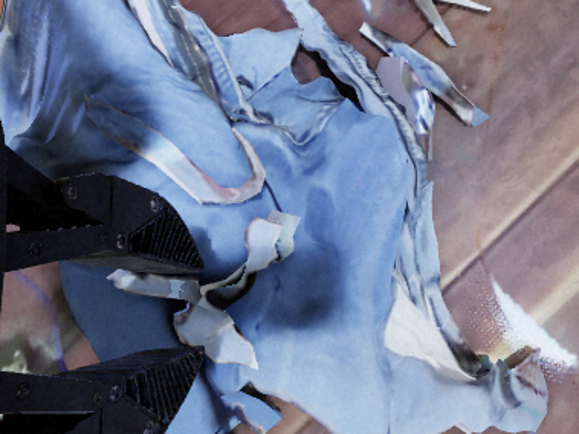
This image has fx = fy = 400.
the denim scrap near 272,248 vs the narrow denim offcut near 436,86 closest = the denim scrap
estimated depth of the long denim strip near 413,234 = 26.7 centimeters
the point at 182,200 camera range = 25.1 centimeters
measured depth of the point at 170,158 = 25.0 centimeters
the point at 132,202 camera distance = 13.9 centimeters
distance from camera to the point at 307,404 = 24.4 centimeters
